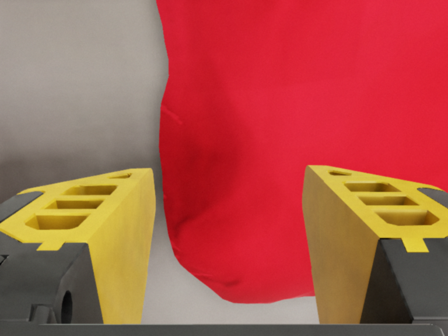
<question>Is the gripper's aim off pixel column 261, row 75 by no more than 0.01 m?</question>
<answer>no</answer>
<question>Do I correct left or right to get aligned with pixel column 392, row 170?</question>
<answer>I'd say right.</answer>
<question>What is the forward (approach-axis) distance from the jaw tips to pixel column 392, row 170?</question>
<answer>Pixel column 392, row 170 is 0.039 m ahead.</answer>
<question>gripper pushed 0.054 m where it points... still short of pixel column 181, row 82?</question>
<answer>no</answer>
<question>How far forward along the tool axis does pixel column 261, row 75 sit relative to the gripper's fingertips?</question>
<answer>0.027 m in the pointing direction.</answer>
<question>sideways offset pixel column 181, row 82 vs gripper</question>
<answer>Estimate: 0.015 m left.</answer>
